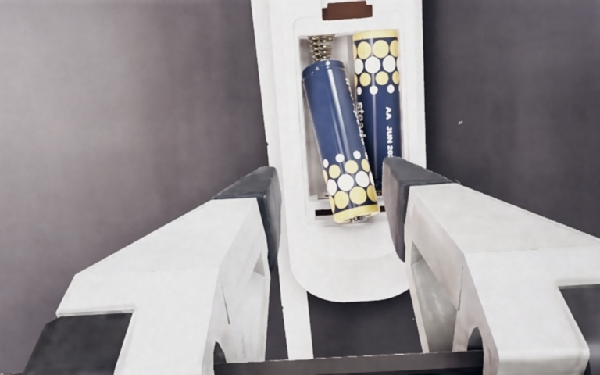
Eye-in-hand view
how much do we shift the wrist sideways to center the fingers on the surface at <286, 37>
1.3 centimetres to the left

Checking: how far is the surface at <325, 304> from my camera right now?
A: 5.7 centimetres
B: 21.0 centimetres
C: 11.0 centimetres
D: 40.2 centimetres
B

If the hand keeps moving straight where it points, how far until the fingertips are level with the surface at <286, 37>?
2.8 centimetres

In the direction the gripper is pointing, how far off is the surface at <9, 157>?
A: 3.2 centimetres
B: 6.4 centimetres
A

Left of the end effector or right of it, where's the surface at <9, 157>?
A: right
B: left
B

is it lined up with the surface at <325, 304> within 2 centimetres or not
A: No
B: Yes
A

